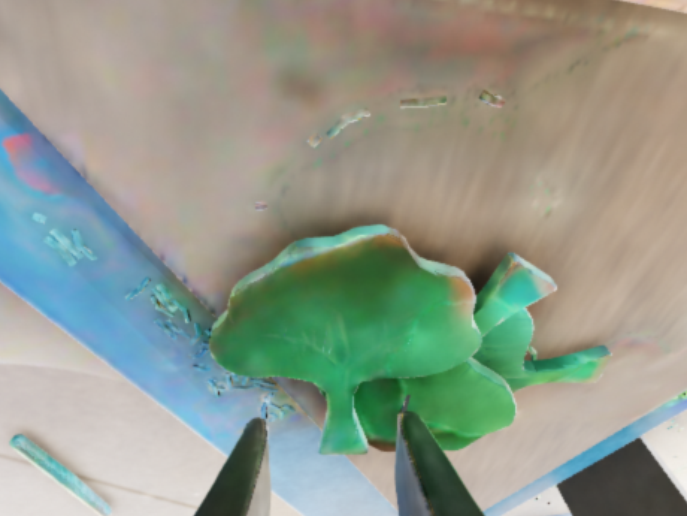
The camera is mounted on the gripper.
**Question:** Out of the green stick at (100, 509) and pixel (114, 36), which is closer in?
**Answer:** Pixel (114, 36)

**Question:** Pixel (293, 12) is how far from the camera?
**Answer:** About 6.2 cm

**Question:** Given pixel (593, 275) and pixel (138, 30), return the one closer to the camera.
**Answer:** Pixel (138, 30)

